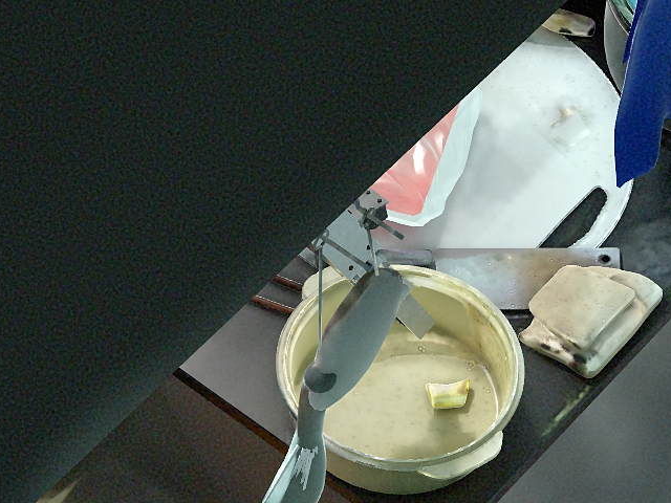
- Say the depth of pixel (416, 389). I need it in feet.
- 9.2 feet from the camera.
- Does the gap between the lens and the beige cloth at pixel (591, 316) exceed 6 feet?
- yes
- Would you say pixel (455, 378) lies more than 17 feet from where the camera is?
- no
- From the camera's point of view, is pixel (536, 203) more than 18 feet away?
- no
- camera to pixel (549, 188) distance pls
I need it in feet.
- Around 9.7 feet.
